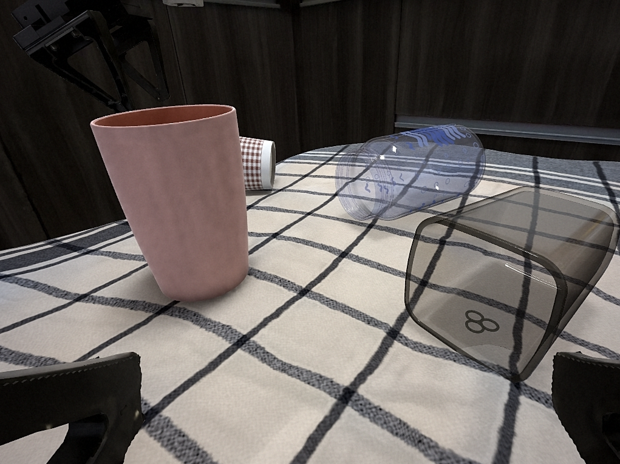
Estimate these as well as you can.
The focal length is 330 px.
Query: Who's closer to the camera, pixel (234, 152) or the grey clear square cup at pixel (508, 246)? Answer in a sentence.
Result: Of pixel (234, 152) and the grey clear square cup at pixel (508, 246), the one in front from the camera's view is the grey clear square cup at pixel (508, 246).
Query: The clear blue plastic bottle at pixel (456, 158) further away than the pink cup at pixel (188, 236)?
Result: yep
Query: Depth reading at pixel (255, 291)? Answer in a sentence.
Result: Pixel (255, 291) lies at roughly 8 inches from the camera.
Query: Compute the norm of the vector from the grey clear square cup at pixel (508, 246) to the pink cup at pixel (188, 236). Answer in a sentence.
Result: The straight-line distance between the grey clear square cup at pixel (508, 246) and the pink cup at pixel (188, 236) is 6 inches.
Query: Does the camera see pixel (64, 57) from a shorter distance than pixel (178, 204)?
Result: nope
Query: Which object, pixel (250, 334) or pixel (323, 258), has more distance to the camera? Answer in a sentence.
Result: Looking at pixel (250, 334) and pixel (323, 258), the one further back is pixel (323, 258).
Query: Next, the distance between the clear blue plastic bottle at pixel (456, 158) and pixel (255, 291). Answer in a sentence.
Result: The distance separating the clear blue plastic bottle at pixel (456, 158) and pixel (255, 291) is roughly 8 inches.
